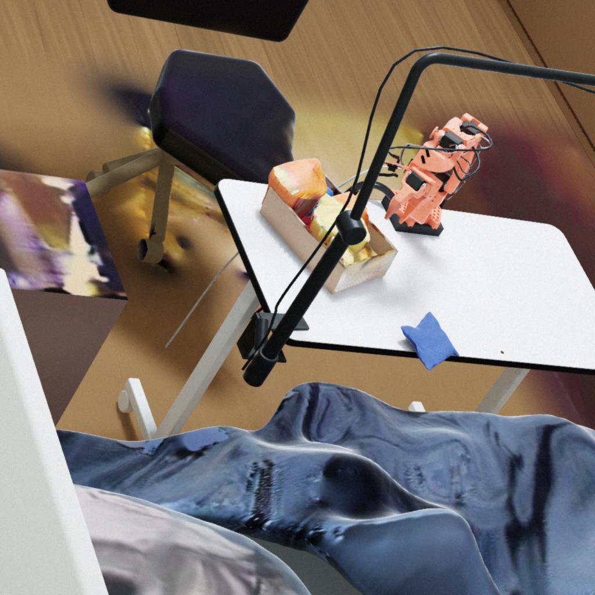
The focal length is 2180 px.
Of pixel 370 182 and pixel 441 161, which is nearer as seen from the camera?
pixel 370 182

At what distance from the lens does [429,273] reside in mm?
4005

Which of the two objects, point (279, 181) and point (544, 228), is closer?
point (279, 181)

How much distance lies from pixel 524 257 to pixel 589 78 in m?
0.736

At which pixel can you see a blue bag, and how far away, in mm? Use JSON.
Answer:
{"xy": [429, 353], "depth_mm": 3796}

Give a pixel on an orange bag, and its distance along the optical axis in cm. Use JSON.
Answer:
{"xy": [304, 180], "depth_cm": 383.8}

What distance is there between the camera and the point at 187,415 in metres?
4.043

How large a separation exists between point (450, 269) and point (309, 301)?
58.4 centimetres

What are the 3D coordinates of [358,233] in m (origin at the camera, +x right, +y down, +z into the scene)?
(0.095, -0.100, 3.425)

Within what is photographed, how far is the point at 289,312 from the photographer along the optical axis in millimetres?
3549

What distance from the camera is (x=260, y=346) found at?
11.910 feet

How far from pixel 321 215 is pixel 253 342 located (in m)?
0.300

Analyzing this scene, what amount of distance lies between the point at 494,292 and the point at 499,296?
12 mm

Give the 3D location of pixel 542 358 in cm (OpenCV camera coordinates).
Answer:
(44.6, 11.1, 397.6)

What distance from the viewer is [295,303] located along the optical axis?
3535mm

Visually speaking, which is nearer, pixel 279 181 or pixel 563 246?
pixel 279 181

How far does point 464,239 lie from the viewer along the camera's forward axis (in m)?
4.140

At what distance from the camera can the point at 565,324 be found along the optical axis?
13.420 ft

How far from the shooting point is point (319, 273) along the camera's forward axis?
11.446ft
